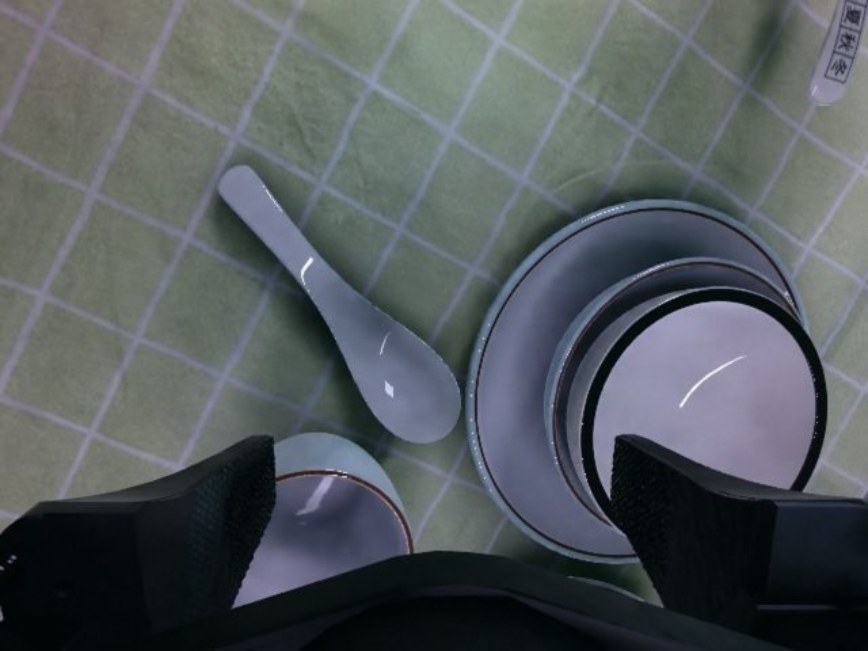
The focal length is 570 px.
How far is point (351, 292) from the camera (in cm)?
24.7
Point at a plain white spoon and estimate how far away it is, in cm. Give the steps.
Pixel: (422, 410)
Endpoints: (228, 171), (447, 434)
Size in the image = √((447 − 228)² + (434 − 171)²) = 342 px
Actual size ≈ 14.2 cm
Distance = focal length × actual size ÷ size in the image = 570 × 14.2 ÷ 342 = 23.7 cm
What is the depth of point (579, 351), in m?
0.261
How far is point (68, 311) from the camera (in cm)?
23.6
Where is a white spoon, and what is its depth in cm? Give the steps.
Pixel: (829, 87)
Endpoints: (822, 45), (857, 57)
Size in the image = √((857 − 822)² + (57 − 45)²) = 37 px
Actual size ≈ 1.6 cm
Distance = focal length × actual size ÷ size in the image = 570 × 1.6 ÷ 37 = 24.6 cm
